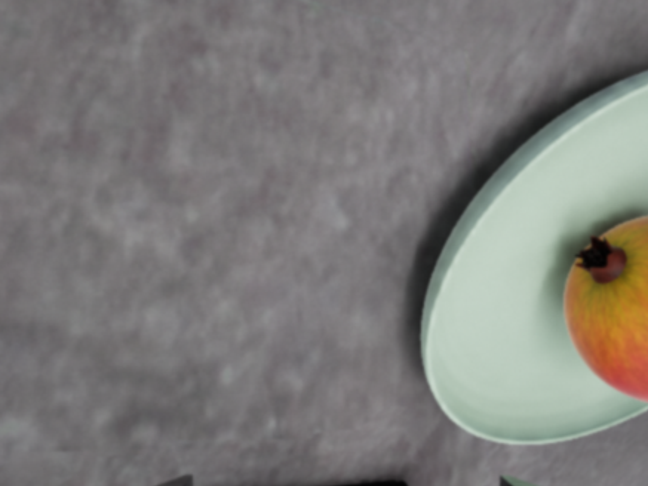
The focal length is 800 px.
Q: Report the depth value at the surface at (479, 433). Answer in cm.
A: It's 36.8 cm away.
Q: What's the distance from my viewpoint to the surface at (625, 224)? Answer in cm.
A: That's 33.2 cm.
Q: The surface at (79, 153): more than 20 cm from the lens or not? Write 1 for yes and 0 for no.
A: 1
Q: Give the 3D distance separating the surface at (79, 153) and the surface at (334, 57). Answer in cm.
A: Close to 8.8 cm.
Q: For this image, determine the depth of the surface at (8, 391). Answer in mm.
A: About 301 mm from the camera.
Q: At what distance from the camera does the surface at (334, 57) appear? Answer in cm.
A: The depth is 26.5 cm.
